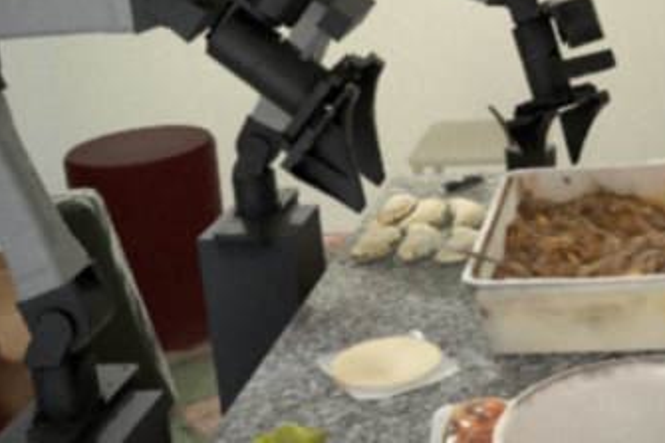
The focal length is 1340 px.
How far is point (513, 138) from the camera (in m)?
1.872
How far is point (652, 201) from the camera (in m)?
1.757
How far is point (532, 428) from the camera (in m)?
1.110
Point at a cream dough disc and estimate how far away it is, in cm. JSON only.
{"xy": [403, 352], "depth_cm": 144.9}
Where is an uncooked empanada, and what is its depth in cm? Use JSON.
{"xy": [364, 249], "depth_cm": 176.3}
